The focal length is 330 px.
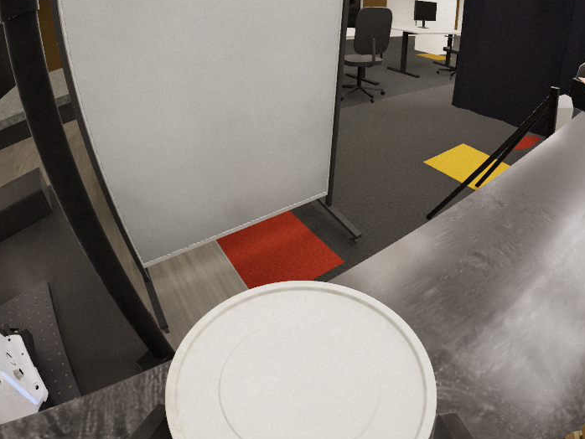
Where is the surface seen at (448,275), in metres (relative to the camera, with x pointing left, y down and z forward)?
(-0.168, 0.064, 0.331)

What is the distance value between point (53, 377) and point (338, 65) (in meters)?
1.453

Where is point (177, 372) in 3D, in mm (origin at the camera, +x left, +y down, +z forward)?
(35, 46, 90)

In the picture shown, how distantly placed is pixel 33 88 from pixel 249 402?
296mm

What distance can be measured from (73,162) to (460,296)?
1.352ft

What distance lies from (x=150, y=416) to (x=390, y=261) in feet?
1.016

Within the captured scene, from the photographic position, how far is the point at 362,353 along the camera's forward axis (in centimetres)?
9.3

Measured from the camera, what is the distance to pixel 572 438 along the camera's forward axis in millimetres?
142

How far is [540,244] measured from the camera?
34.5cm

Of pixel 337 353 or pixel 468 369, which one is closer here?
pixel 337 353

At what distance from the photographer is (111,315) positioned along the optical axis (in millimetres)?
547

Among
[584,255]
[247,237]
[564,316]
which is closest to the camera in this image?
[564,316]

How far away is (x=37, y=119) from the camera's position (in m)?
0.228

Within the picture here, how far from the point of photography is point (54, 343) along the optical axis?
474 millimetres

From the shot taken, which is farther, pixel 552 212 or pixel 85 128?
pixel 85 128

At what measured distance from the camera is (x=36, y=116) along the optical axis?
0.227 meters

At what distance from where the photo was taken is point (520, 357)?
239 mm

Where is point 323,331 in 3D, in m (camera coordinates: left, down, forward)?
(-0.009, 0.035, 0.101)

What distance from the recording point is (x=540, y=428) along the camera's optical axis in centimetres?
18.2

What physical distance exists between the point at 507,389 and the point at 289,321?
24.4 centimetres

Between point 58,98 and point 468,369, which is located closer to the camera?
point 468,369

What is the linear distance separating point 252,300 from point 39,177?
3.459ft

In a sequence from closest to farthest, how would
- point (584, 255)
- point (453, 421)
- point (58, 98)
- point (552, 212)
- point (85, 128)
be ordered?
point (453, 421) → point (584, 255) → point (552, 212) → point (85, 128) → point (58, 98)
